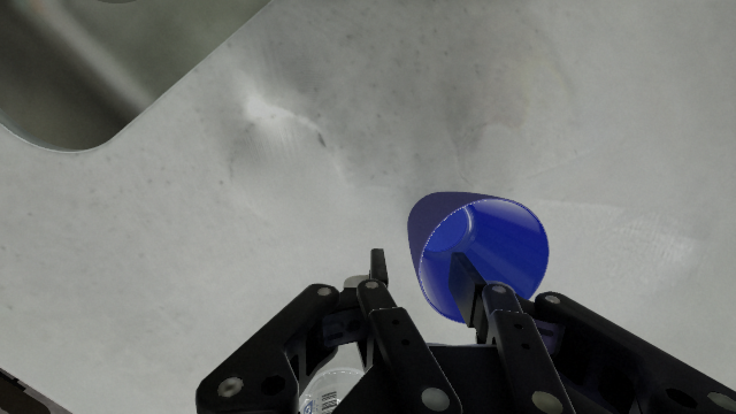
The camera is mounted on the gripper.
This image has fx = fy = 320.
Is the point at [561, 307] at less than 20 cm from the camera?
Yes.
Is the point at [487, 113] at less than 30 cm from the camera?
Yes.
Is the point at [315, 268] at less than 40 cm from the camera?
Yes.
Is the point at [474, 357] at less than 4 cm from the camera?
No.
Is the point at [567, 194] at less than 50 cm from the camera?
Yes.
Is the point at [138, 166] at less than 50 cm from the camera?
Yes.
